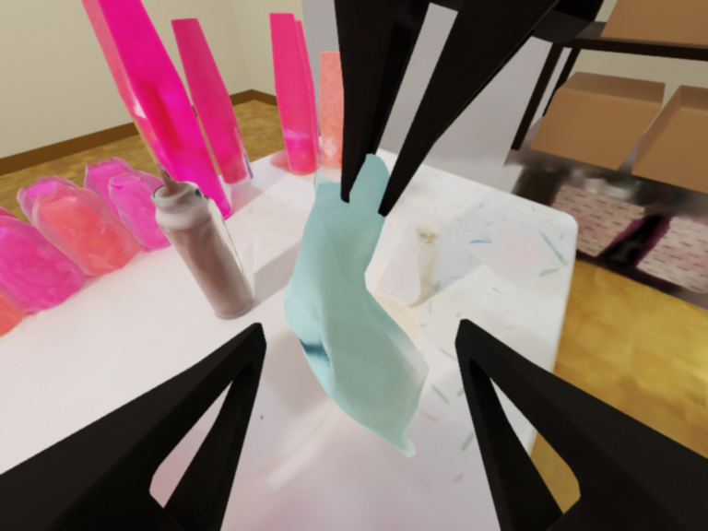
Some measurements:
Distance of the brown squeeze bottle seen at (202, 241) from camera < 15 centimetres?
No
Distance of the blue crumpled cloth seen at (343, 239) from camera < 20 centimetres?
Yes
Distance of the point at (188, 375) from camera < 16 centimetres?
Yes
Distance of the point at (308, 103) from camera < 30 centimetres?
No
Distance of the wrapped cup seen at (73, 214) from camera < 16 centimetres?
No
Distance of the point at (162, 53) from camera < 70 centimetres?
Yes
